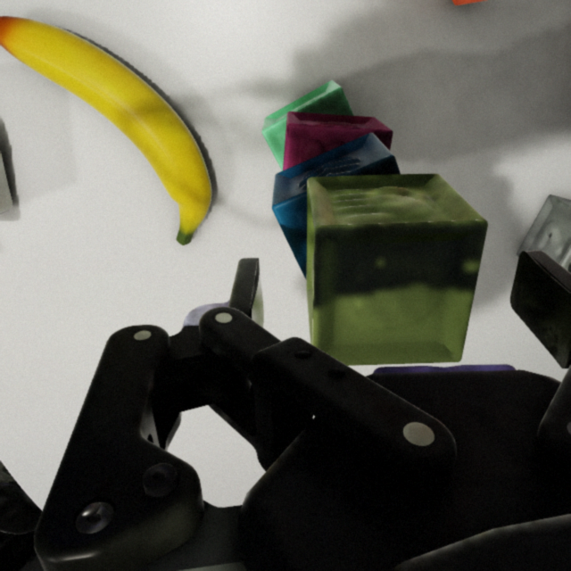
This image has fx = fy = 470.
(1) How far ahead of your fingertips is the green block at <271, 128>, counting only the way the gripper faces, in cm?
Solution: Something like 14.2 centimetres.
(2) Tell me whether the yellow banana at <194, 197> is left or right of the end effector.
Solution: Left!
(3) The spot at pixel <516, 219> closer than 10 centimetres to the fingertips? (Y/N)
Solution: N
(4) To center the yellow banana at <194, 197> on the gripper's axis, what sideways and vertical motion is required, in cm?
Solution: The gripper should go 9.9 centimetres to the left and 2.7 centimetres down.
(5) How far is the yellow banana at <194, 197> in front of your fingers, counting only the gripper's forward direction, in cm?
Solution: Roughly 16.5 centimetres.
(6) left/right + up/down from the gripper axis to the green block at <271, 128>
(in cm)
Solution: To center the green block at <271, 128> on the tool axis, the gripper moves 4.3 centimetres to the left and 2.4 centimetres up.
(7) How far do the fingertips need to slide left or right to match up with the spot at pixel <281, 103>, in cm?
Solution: 3.7 centimetres to the left, more or less.
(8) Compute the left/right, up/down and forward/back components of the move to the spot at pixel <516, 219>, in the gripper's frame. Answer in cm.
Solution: The TCP reaches the spot at pixel <516, 219> after a tool-frame translation of 14.8 centimetres to the right, 5.5 centimetres down and 19.6 centimetres forward.
